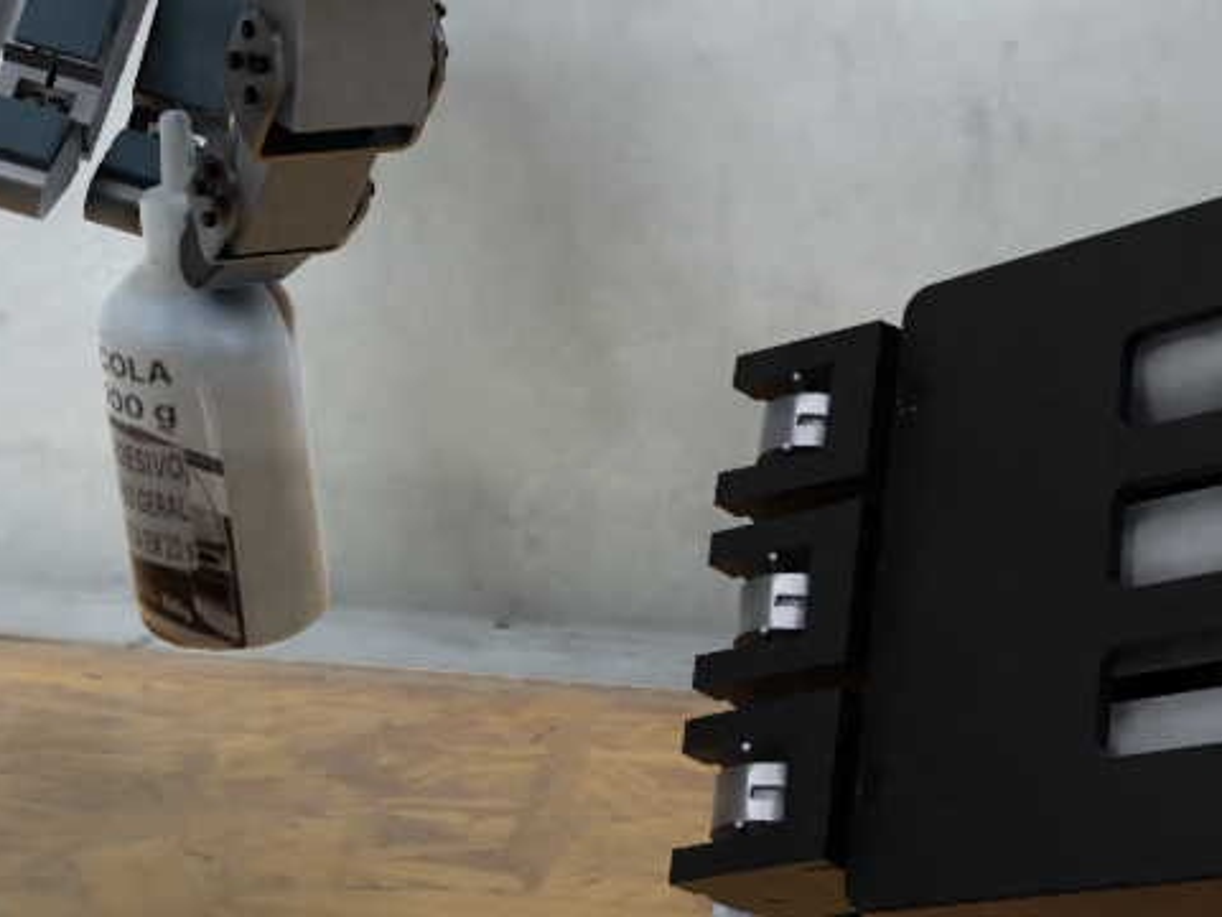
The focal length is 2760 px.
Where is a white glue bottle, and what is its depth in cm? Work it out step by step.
Location: (166, 360)
Edges: (114, 463), (310, 439)
Size in the image = sqrt((310 - 114)**2 + (463 - 439)**2) = 197 px
Actual size ~ 4.9 cm
Depth = focal length * actual size / size in the image = 2760 * 4.9 / 197 = 68.6 cm
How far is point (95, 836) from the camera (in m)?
0.713
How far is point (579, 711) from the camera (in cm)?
79.3
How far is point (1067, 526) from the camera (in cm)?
39.0
